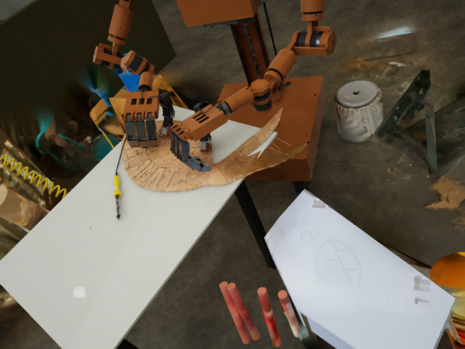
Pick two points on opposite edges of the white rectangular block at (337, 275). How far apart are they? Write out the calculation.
Physical size ~ 51.4 cm
Opposite edges: (271, 227), (434, 346)
Apparent size = sqrt((434 - 271)**2 + (346 - 227)**2) = 202 px
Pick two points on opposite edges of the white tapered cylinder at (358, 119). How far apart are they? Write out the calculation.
Physical size ~ 33.0 cm
Opposite edges: (357, 80), (360, 142)
Apparent size = sqrt((360 - 357)**2 + (142 - 80)**2) = 62 px
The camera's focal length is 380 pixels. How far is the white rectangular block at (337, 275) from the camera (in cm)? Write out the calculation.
Depth = focal length * physical size / apparent size = 380 * 51.4 / 202 = 96.7 cm
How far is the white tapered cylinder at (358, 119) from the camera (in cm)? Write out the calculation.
Depth = focal length * physical size / apparent size = 380 * 33.0 / 62 = 202.3 cm
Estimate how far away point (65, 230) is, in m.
1.31
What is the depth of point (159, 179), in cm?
132.9
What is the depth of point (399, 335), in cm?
89.6
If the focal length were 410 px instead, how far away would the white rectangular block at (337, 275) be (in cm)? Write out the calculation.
Depth = focal length * physical size / apparent size = 410 * 51.4 / 202 = 104.3 cm
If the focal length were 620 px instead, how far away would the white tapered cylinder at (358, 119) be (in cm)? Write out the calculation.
Depth = focal length * physical size / apparent size = 620 * 33.0 / 62 = 330.0 cm
